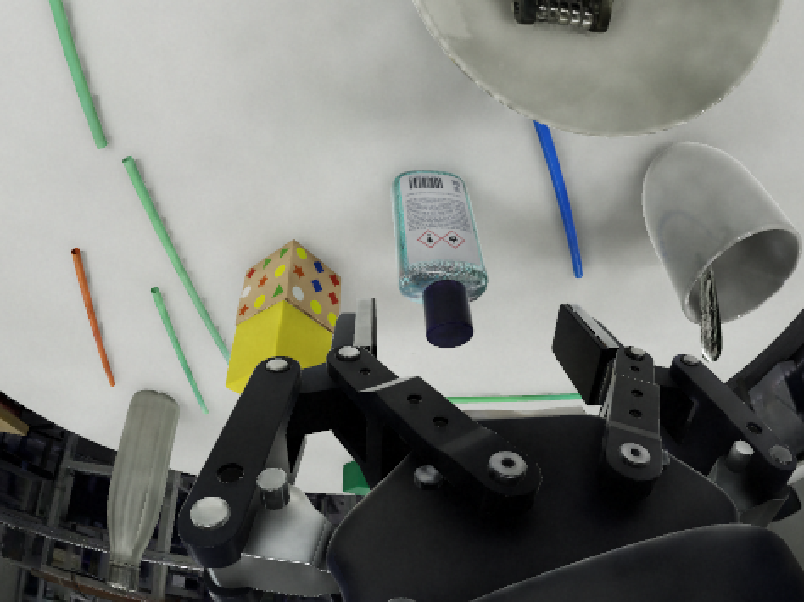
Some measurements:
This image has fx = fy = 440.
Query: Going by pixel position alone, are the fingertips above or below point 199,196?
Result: The fingertips appear below point 199,196 in the photo.
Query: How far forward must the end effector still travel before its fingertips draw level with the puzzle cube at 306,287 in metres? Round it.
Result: The puzzle cube at 306,287: 0.13 m.
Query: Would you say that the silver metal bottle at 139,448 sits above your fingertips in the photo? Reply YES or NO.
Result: NO.
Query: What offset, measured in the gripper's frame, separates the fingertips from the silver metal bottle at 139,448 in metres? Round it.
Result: It needs 0.30 m to the left, 0.27 m down and 0.19 m forward.
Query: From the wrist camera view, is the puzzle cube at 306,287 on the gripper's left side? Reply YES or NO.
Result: YES.
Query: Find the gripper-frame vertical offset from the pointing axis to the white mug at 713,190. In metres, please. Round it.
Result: Should be 0.06 m up.
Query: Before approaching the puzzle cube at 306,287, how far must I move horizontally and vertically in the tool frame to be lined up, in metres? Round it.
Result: To line the gripper up with the puzzle cube at 306,287 in its own frame, it should move 0.08 m to the left and 0.04 m down.
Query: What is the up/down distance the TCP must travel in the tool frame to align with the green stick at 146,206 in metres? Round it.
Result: Nudge it 0.02 m up.
